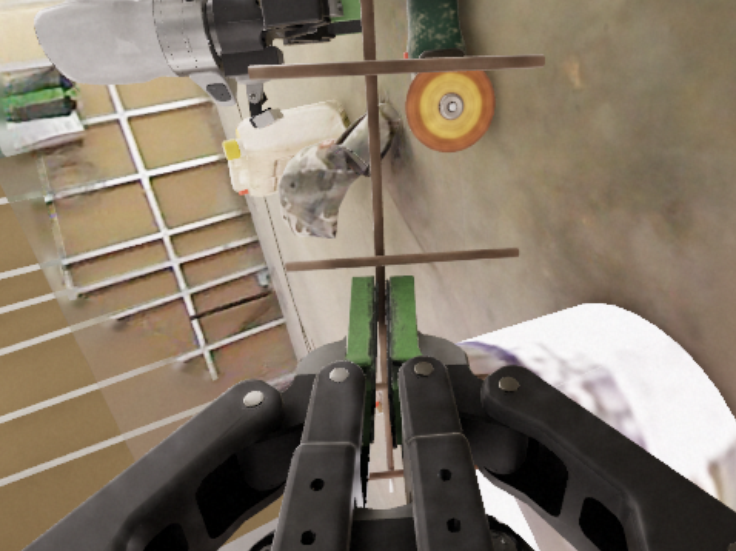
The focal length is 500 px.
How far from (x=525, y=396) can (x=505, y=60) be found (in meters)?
0.076

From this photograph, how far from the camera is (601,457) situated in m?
0.094

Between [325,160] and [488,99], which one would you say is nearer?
[488,99]

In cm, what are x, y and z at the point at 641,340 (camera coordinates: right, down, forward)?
(25.4, 5.7, 44.3)

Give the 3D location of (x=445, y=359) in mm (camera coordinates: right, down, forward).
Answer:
(21, 20, 127)

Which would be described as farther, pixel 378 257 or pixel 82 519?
pixel 378 257

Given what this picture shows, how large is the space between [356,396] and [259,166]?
98.8 centimetres

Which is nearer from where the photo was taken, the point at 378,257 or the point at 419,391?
the point at 419,391

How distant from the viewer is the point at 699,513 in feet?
0.275

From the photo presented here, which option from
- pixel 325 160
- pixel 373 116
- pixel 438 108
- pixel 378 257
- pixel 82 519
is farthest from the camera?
pixel 325 160

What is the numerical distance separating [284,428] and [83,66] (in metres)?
0.556

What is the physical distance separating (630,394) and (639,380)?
19mm

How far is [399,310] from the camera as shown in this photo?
0.141 metres

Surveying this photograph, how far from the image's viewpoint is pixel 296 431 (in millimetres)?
115

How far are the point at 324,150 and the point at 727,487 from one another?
2.174 feet

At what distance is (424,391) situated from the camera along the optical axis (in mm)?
112

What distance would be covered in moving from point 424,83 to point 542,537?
17.64 inches

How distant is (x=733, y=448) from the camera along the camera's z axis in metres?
0.407

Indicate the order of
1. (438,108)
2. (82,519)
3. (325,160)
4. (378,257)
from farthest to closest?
(325,160), (438,108), (378,257), (82,519)

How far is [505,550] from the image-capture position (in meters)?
0.086

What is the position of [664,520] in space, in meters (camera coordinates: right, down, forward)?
(0.050, 0.040, 0.083)

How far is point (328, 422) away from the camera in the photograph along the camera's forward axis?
108 mm

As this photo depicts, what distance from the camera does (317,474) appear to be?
0.093 meters
